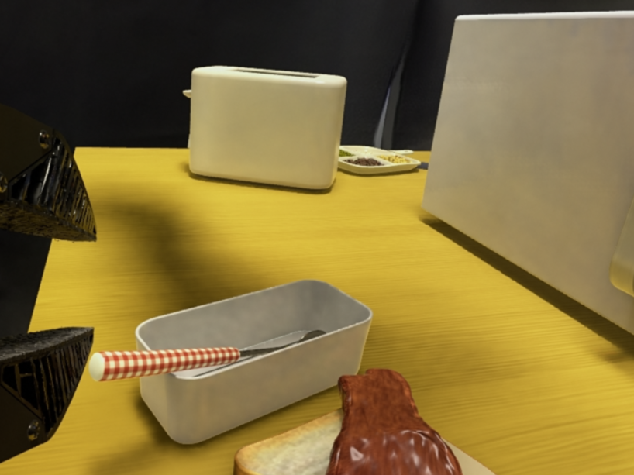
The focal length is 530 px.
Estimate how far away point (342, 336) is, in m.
0.33
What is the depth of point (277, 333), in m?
0.39
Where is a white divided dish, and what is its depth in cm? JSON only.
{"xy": [383, 159], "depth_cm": 97.6}
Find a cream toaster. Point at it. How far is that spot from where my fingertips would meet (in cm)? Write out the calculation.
Where the fingertips would meet: pixel (84, 284), depth: about 19.8 cm
Cream toaster: pixel (246, 107), depth: about 75.6 cm
Forward = object depth - fingertip depth = 75.6 - 19.8 = 55.8 cm
Right of the fingertips: about 3.5 cm
Down from the fingertips: about -21.6 cm
Distance = sqrt(forward^2 + right^2 + down^2) = sqrt(55.8^2 + 3.5^2 + (-21.6)^2) = 59.9 cm
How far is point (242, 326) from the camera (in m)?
0.37
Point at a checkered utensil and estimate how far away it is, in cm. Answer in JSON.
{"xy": [100, 366], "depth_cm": 24.1}
